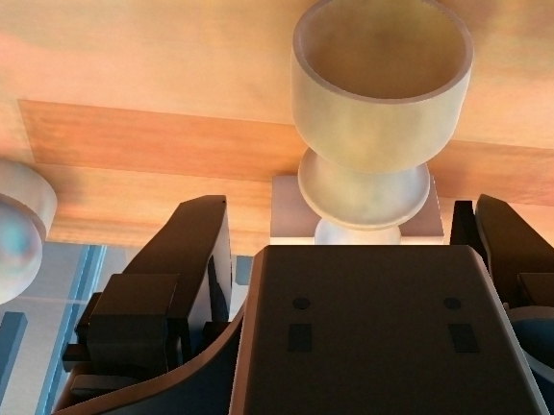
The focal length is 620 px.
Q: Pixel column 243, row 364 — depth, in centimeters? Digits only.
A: 6.0
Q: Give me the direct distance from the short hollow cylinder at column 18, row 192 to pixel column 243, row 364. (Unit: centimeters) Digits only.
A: 18.9
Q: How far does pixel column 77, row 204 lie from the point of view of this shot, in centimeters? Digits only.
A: 25.0
